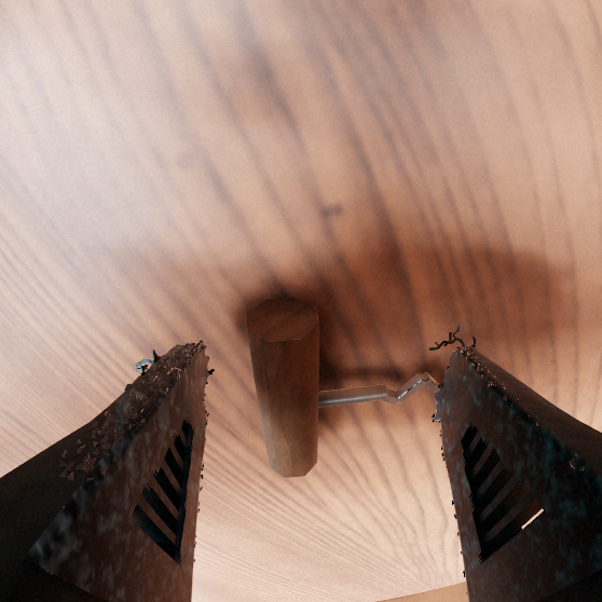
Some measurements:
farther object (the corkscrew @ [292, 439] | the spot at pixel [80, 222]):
The corkscrew @ [292, 439].
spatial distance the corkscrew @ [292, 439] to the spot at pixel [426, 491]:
4.0 inches.
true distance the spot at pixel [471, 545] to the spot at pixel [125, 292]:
4.0 inches.
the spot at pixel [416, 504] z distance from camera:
6.6 inches.
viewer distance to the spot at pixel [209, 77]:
2.4 inches.
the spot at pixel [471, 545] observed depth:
2.4 inches.
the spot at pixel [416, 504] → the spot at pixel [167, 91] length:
7.8 inches.
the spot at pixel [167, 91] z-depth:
2.5 inches.
